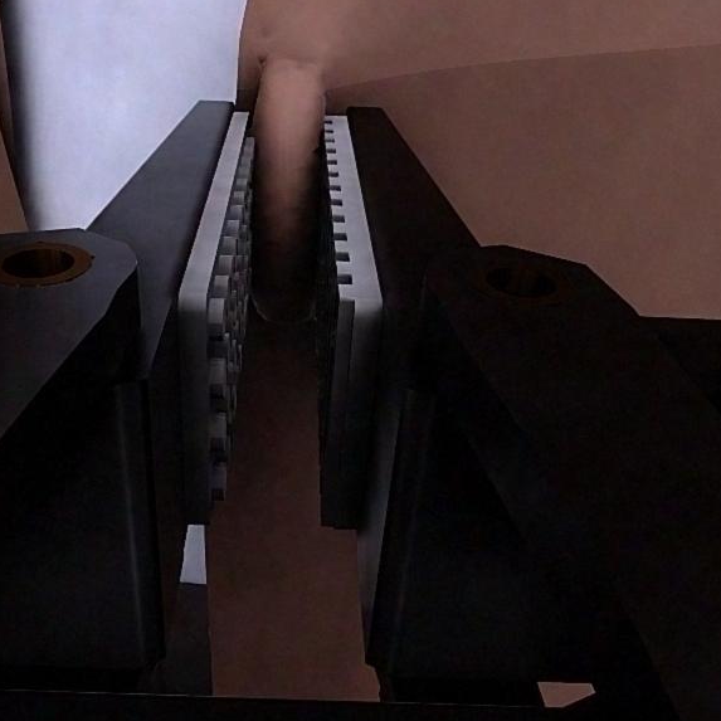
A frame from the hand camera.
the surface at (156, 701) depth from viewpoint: 26 mm
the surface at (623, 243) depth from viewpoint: 161 mm
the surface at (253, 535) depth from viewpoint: 145 mm
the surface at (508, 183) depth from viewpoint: 137 mm
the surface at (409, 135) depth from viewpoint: 118 mm
